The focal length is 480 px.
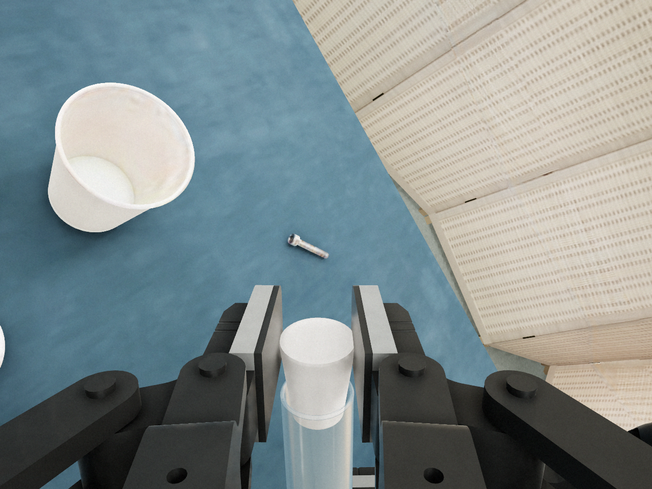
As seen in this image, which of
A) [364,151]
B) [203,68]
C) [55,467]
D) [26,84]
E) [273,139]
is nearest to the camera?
[55,467]

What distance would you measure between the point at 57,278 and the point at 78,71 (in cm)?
15.4

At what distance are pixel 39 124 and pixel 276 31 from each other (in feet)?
0.840

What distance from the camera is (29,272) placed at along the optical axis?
0.296 m

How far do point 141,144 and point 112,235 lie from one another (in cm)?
6.8

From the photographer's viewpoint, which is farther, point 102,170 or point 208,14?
point 208,14

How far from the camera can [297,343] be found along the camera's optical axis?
0.417 feet

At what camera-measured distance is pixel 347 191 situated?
1.610ft

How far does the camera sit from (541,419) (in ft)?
0.246

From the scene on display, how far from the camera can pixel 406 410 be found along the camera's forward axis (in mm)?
77

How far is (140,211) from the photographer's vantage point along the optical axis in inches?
10.97

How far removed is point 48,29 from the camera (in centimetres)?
34.0

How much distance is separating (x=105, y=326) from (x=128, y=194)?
0.094 m

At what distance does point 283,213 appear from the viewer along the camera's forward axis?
43.2 centimetres

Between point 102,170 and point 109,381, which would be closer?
point 109,381

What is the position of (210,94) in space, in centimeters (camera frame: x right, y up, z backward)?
(-10.1, 13.0, -41.3)

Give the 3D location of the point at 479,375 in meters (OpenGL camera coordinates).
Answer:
(0.178, -0.152, -0.552)

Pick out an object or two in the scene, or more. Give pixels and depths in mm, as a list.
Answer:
- white paper cup (107, 154): 331 mm
- silver screw (293, 239): 419 mm
